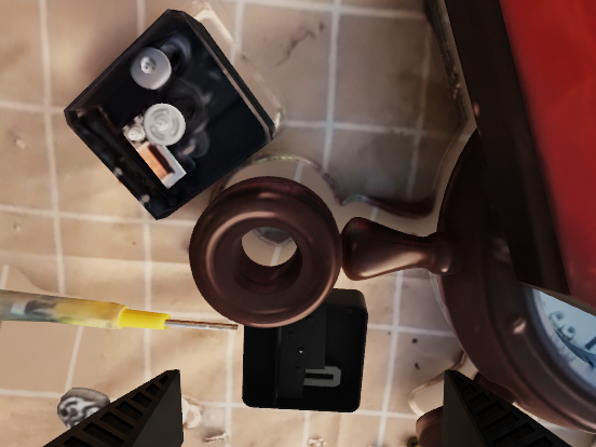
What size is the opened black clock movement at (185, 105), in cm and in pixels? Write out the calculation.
True size ≈ 6.3 cm
Edges: (113, 173), (231, 64)
Size in pixels = √((231 − 113)² + (173 − 64)²) = 161 px
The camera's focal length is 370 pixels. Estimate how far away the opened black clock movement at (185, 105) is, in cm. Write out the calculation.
Depth = focal length × true size / size in pixels = 370 × 6.3 / 161 = 14.5 cm
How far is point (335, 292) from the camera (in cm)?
17.8
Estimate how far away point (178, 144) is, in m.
0.161
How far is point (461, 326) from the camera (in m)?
0.162
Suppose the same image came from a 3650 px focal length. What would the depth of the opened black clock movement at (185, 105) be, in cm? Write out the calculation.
Depth = focal length × true size / size in pixels = 3650 × 6.3 / 161 = 142.8 cm
